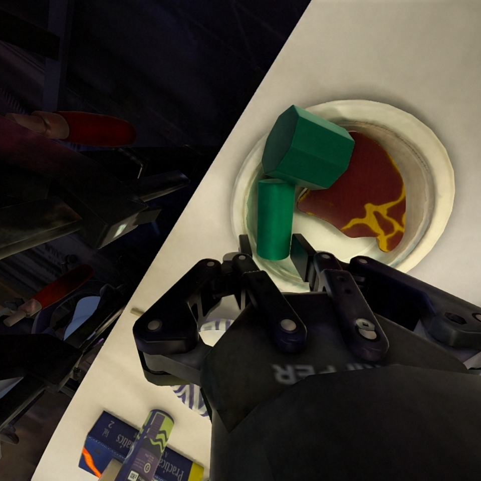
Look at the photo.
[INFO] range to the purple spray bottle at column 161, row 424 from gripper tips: 0.39 m
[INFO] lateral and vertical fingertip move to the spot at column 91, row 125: left by 0.14 m, up by 0.09 m
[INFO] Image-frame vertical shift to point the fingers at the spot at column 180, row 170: up
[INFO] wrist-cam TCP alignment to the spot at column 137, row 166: left by 0.17 m, up by 0.04 m
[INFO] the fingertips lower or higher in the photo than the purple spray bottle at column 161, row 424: higher
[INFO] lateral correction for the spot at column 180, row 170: left by 0.14 m
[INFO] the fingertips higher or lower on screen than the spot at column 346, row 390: higher
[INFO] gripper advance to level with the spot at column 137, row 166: 0.18 m
